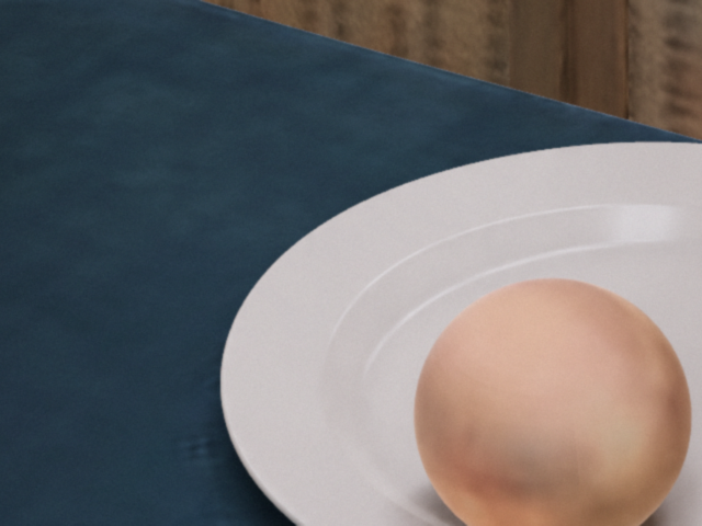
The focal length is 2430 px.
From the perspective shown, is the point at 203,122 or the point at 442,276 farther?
the point at 203,122

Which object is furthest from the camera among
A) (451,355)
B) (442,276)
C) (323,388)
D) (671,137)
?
(671,137)

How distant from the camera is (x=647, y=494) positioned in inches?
20.65

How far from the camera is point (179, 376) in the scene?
0.632 m

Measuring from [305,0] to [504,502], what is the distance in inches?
27.76

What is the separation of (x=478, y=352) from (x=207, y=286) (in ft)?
0.531

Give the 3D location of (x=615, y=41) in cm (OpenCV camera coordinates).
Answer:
(11.6, -9.7, 106.2)

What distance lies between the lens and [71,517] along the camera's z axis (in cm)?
58.3

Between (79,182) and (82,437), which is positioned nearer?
(82,437)

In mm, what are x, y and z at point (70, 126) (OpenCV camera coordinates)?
(-87, -43, 756)

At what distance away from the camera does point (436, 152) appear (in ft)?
2.376

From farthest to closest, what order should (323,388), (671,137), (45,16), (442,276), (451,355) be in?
(45,16), (671,137), (442,276), (323,388), (451,355)

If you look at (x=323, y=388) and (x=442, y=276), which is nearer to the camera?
(x=323, y=388)

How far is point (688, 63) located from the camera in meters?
1.049

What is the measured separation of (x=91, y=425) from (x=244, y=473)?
0.047 meters

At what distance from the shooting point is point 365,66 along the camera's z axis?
0.776 meters

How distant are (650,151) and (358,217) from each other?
0.086m

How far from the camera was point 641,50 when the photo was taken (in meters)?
1.061

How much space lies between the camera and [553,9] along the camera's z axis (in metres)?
1.067

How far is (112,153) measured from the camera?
0.739m

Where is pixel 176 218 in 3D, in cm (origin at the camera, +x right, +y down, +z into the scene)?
(-5.1, -1.3, 70.2)

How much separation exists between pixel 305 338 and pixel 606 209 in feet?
0.328
